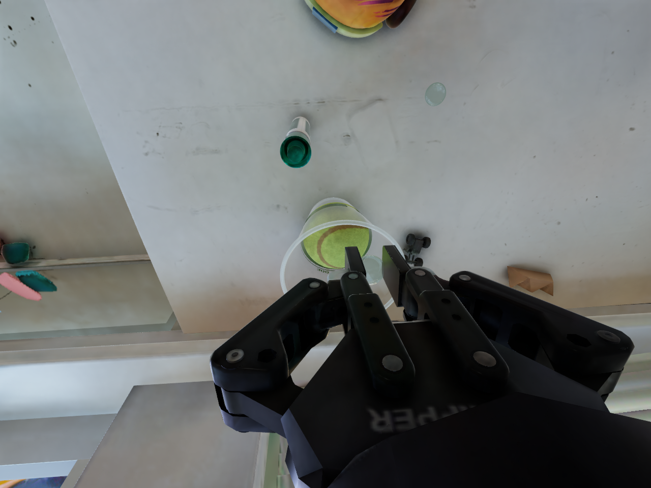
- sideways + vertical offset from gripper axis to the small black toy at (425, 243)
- Right 89 mm / down 40 mm
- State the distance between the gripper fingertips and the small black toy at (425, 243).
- 161 mm
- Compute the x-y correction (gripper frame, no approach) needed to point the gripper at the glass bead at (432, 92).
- Right 70 mm / up 108 mm
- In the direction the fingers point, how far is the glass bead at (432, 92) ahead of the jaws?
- 113 mm
